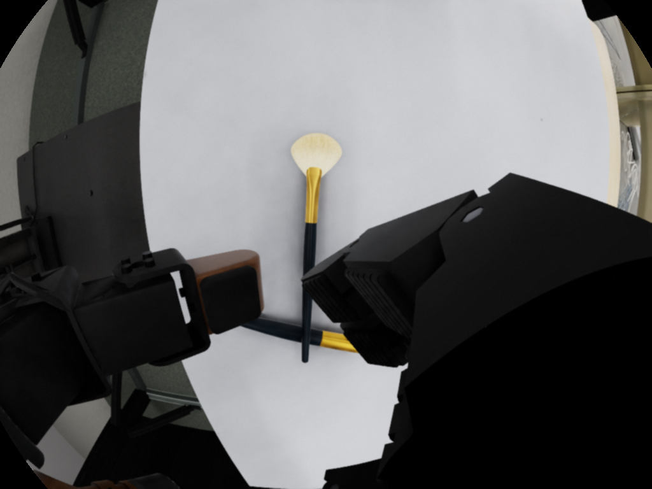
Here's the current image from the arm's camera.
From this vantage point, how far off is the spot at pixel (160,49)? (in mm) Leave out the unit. 125
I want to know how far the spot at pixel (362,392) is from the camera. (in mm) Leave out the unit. 222
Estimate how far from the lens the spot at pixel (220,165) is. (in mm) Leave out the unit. 156
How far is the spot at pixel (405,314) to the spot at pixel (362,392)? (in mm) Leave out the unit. 223
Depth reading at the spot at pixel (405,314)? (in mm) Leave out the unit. 44
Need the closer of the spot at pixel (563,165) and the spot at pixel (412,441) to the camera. spot at pixel (412,441)
